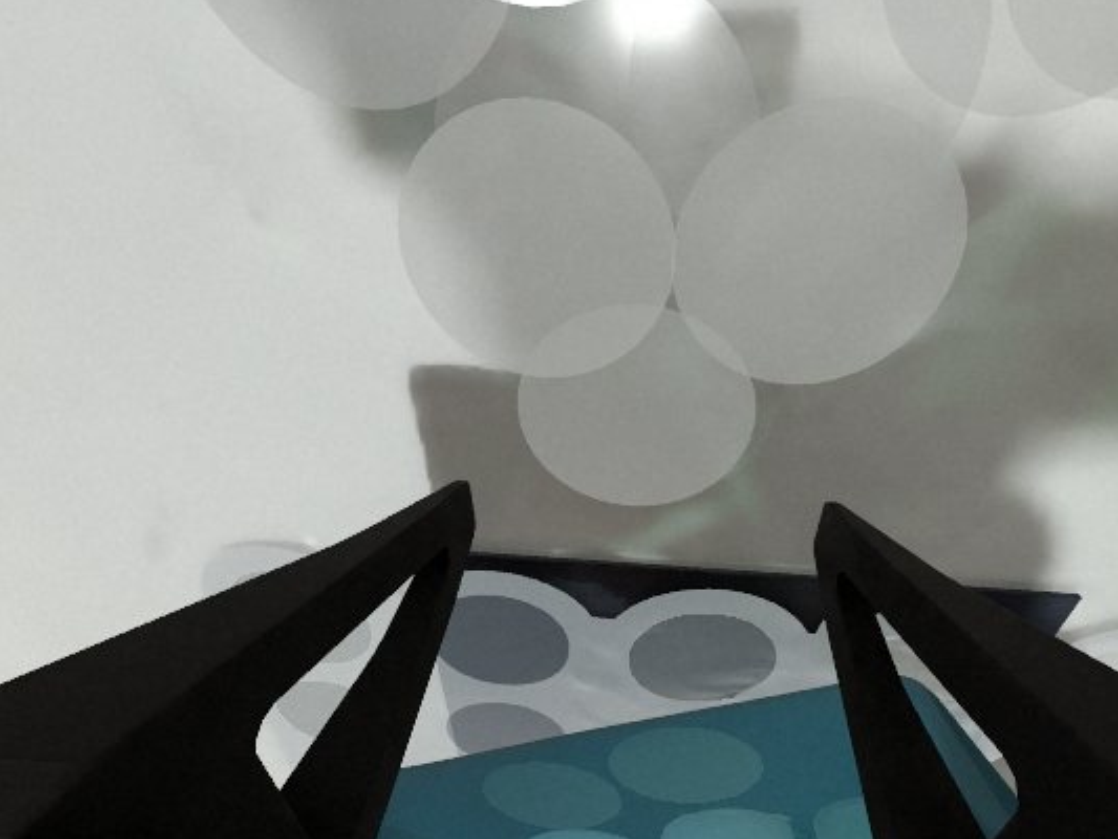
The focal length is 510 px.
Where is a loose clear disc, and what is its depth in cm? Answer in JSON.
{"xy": [636, 441], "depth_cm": 13.8}
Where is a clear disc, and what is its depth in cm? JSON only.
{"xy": [531, 206], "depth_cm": 10.3}
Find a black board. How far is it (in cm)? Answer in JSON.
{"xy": [584, 582], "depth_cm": 16.7}
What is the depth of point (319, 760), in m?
0.083
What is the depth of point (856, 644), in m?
0.095
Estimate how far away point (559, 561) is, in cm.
16.3
